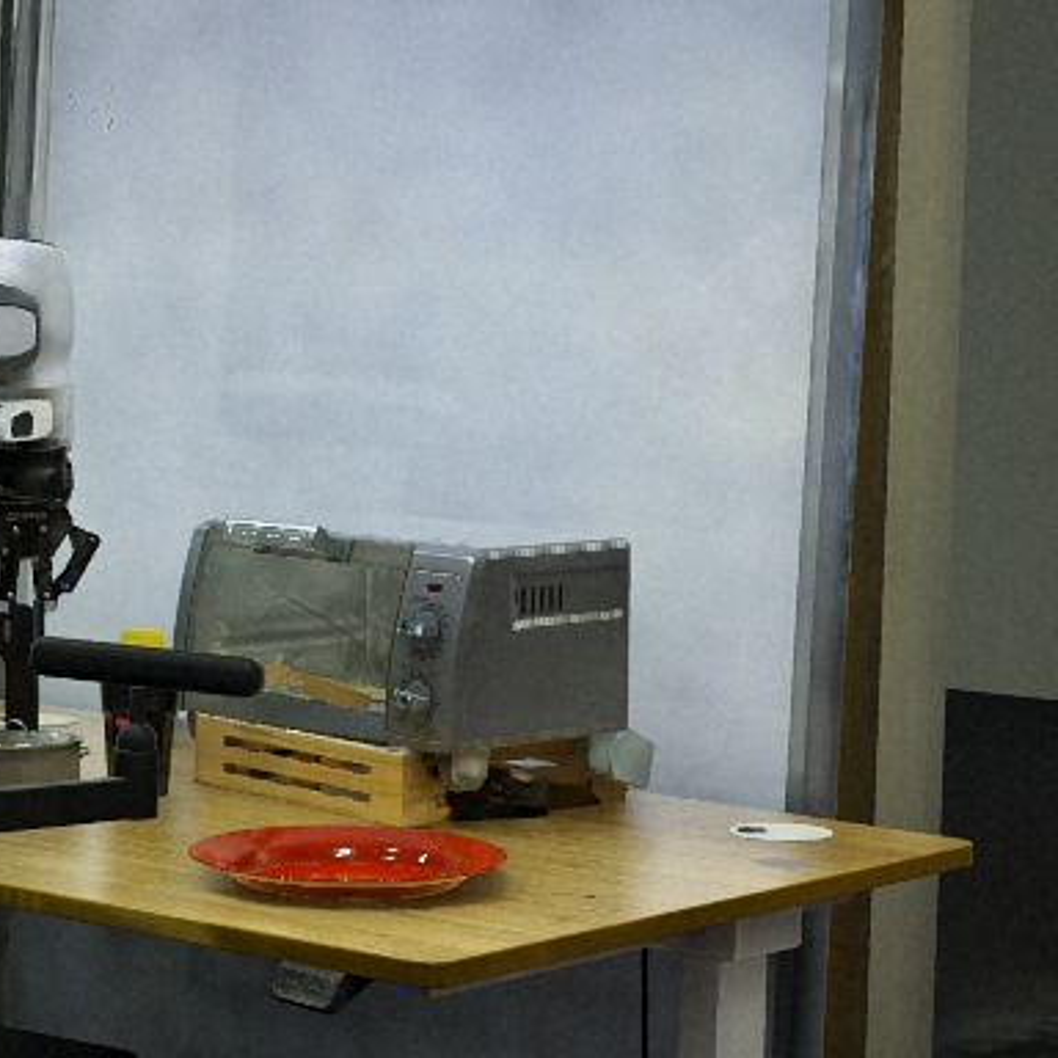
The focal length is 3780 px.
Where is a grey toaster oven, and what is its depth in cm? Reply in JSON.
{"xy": [461, 668], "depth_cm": 327.1}
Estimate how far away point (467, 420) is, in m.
3.73
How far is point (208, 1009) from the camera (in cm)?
394.3
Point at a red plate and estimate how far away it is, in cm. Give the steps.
Pixel: (265, 861)
Edge pixels: (196, 862), (506, 862)
Apparent span = 506 - 196 = 310 px
Physical span ≈ 24.9 cm
Distance from the camera = focal length · physical span / apparent span = 3780 · 24.9 / 310 = 303.6 cm
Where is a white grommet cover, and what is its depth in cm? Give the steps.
Pixel: (772, 836)
Edge pixels: (730, 833), (834, 833)
Apparent span = 834 - 730 = 104 px
Physical span ≈ 9.2 cm
Distance from the camera = focal length · physical span / apparent span = 3780 · 9.2 / 104 = 334.4 cm
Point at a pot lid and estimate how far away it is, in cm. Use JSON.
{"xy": [26, 742], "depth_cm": 335.7}
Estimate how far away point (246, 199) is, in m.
3.90
